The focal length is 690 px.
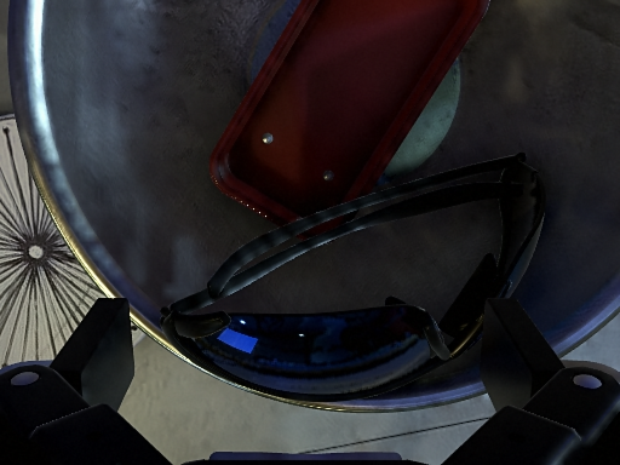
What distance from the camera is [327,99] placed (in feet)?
0.77

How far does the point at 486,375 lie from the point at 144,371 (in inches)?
6.31

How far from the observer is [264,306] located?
0.769ft

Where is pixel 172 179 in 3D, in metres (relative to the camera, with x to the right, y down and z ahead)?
(-0.048, -0.018, 0.243)

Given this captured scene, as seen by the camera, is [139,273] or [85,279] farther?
[85,279]

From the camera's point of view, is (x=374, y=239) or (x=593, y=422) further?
(x=374, y=239)

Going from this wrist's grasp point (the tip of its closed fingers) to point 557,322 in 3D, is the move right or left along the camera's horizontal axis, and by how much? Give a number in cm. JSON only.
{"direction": "right", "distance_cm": 7.3}

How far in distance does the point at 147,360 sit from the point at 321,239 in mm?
109

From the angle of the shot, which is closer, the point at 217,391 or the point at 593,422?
the point at 593,422

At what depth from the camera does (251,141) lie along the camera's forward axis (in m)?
0.24

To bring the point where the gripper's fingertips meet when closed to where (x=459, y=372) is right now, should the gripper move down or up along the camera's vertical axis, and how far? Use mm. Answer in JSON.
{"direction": "down", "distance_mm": 20}

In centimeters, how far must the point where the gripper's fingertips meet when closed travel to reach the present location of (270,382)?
2.2

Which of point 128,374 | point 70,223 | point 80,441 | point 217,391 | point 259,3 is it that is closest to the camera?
point 80,441

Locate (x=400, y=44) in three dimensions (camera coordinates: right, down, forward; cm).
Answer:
(3.0, -6.3, 23.0)

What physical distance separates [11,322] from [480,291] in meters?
0.18

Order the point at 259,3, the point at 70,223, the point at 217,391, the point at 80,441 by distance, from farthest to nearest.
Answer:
the point at 217,391 > the point at 259,3 > the point at 70,223 > the point at 80,441

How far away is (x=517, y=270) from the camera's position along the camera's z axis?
0.19 m

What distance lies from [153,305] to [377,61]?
4.26 inches

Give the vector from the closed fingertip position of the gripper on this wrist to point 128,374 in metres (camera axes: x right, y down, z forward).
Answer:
(-0.043, 0.012, -0.016)

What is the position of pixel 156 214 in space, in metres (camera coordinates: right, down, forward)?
(-0.051, -0.006, 0.232)

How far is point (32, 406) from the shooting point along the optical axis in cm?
11.3

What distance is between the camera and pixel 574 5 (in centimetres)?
23.4

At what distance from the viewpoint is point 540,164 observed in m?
0.25

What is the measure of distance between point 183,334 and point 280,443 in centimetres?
12.2

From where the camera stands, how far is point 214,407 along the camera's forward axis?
282 millimetres

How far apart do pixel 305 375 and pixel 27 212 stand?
140 millimetres

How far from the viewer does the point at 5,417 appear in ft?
0.37
